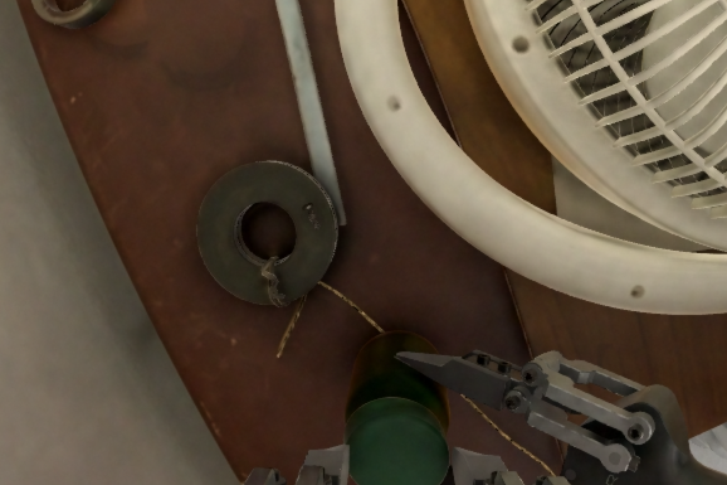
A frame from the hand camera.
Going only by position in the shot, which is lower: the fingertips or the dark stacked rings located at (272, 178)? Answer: The fingertips.
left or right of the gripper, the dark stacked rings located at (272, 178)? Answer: Left.
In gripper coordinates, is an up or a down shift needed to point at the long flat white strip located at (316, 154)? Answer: Up.
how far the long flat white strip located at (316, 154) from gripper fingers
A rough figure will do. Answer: Approximately 15 centimetres.
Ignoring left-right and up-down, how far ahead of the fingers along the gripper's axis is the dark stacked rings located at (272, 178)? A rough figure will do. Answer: Approximately 5 centimetres.
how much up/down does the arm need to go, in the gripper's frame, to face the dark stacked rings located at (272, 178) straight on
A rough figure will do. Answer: Up: 11 centimetres.
